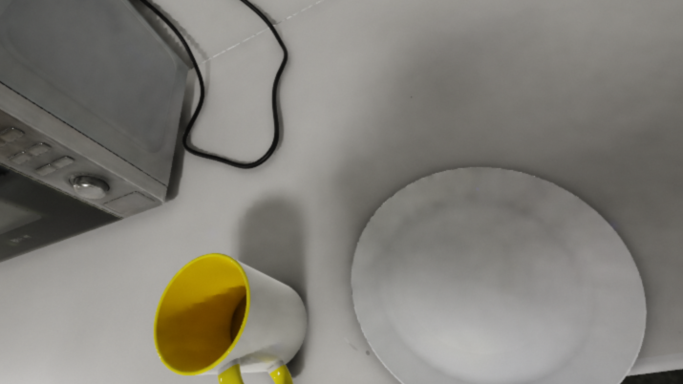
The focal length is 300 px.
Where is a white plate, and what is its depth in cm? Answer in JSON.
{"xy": [468, 249], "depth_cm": 24.5}
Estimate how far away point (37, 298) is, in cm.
44.0
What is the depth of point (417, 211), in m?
0.272
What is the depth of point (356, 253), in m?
0.263
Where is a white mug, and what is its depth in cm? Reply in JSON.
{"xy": [200, 330], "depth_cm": 24.9}
